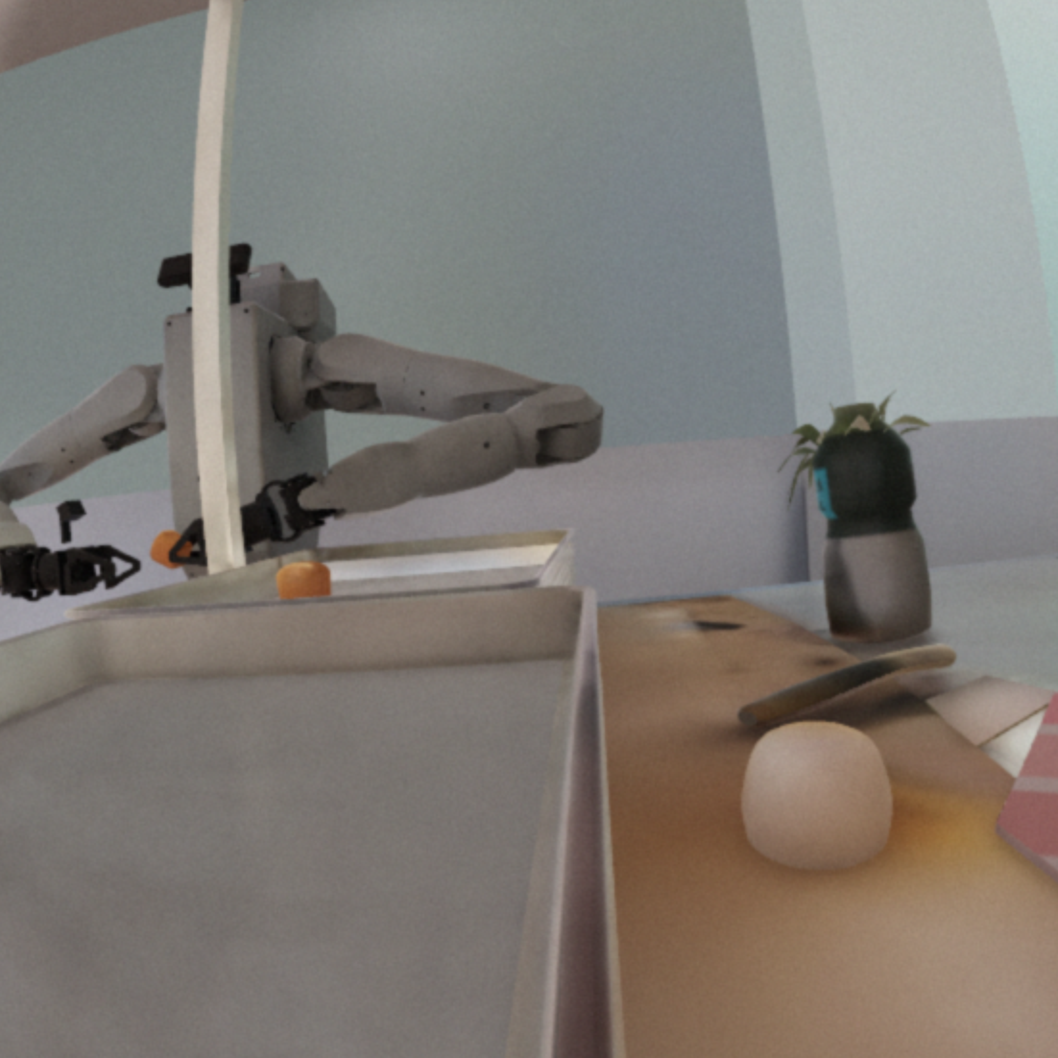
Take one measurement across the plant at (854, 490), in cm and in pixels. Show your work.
Actual size ≈ 24.0 cm
Edges: (854, 405), (854, 642)
Size in pixels = 642 - 405 = 237 px
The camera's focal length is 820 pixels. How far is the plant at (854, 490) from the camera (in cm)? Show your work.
Distance = focal length · actual size / size in pixels = 820 · 24.0 / 237 = 83.0 cm
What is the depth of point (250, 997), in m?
0.158
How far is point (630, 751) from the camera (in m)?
0.517
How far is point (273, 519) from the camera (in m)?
1.069
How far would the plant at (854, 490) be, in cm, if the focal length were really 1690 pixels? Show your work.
Distance = focal length · actual size / size in pixels = 1690 · 24.0 / 237 = 171.1 cm
